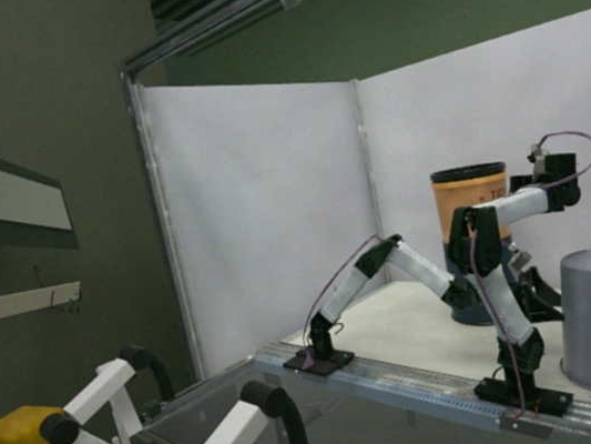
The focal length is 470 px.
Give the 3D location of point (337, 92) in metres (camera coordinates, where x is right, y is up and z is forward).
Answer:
(0.185, 0.561, 2.050)

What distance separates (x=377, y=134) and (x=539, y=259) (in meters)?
0.857

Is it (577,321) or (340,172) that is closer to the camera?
(577,321)

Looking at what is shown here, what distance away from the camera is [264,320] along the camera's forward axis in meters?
1.713

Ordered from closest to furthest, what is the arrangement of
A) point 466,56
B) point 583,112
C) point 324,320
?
point 324,320 → point 583,112 → point 466,56

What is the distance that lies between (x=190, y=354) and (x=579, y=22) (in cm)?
163.6

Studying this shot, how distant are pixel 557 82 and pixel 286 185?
1016mm

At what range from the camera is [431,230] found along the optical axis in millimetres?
2017

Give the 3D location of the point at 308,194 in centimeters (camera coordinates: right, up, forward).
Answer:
(5.5, 10.9, 190.0)

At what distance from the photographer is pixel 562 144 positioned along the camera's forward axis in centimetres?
157.5

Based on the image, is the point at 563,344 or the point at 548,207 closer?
the point at 548,207

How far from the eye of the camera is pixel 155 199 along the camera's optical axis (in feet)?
4.763

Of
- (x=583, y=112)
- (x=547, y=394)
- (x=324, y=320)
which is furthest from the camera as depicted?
(x=583, y=112)

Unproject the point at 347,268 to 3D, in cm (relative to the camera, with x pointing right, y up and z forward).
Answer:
(22.8, -20.0, 204.1)

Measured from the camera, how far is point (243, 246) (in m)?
1.666

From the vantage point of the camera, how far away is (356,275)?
4.382 feet

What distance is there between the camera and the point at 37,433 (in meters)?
1.219

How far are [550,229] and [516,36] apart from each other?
697mm

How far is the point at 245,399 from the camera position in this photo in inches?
25.98

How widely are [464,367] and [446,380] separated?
0.249ft

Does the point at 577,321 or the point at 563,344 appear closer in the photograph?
the point at 577,321

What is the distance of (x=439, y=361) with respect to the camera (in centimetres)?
129.7

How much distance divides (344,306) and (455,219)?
1.710 feet
